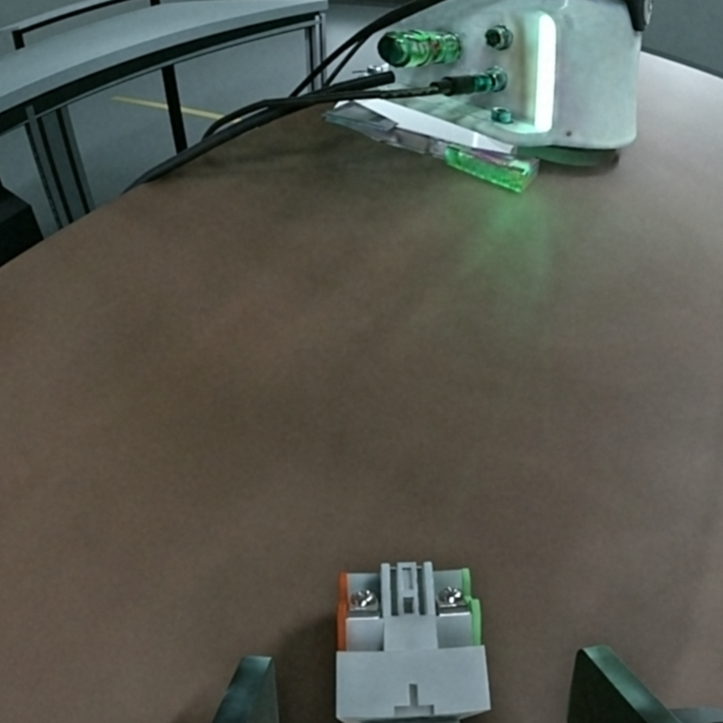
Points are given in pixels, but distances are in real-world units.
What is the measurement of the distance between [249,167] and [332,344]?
180 mm

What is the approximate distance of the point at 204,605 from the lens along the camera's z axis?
13.0cm

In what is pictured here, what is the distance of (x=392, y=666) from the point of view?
0.289 ft

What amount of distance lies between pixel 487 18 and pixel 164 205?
24.0 centimetres

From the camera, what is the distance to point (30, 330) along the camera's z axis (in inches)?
8.29

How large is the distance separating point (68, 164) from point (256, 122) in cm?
72.5

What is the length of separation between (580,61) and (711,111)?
1.297ft

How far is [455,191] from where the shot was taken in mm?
288

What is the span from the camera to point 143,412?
7.02 inches

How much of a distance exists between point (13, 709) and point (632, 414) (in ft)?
0.765

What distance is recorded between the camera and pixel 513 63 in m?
0.276

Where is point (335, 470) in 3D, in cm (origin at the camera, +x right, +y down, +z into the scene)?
(-0.9, 3.6, 16.2)

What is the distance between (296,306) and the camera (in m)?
0.218

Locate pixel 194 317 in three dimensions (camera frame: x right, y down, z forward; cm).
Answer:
(-7.4, -1.9, 21.5)

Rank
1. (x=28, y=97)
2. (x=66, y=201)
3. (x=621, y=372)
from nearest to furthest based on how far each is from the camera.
(x=621, y=372)
(x=28, y=97)
(x=66, y=201)

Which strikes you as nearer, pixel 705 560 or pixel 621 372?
pixel 705 560

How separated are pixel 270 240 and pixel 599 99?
23.1 cm

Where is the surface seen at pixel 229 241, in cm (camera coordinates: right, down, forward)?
(-7.0, -6.3, 25.5)

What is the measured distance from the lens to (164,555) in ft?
0.461

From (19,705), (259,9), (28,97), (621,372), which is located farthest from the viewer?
(259,9)

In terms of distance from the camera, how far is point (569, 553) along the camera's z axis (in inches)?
5.45

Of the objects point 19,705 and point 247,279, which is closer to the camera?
point 19,705

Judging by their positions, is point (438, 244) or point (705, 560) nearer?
point (705, 560)
